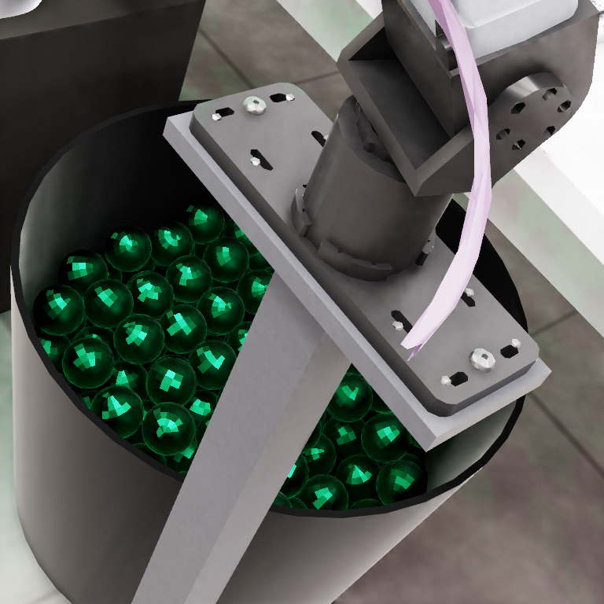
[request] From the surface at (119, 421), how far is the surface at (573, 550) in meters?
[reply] 0.7
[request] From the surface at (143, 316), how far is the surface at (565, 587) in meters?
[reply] 0.7
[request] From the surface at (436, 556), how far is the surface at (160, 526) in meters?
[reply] 0.5
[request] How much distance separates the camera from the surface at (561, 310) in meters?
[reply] 1.7
